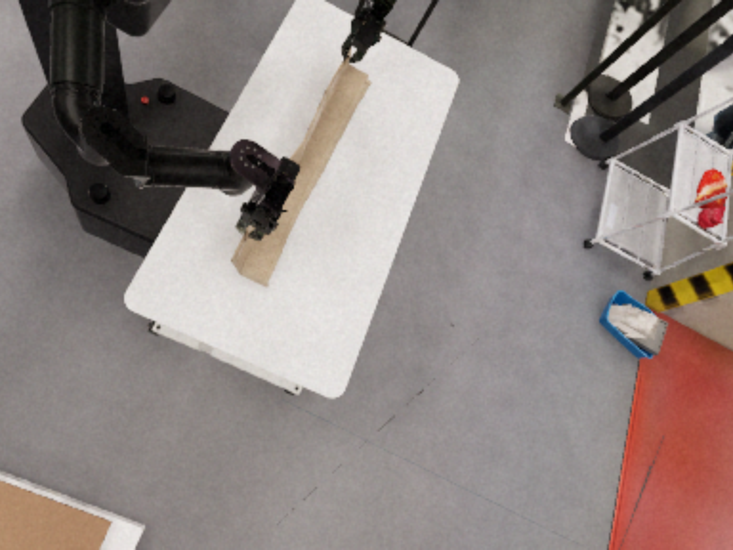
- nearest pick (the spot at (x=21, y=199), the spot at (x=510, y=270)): spot at (x=21, y=199)
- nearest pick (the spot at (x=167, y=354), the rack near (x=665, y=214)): spot at (x=167, y=354)
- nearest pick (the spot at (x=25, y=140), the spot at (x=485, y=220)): spot at (x=25, y=140)
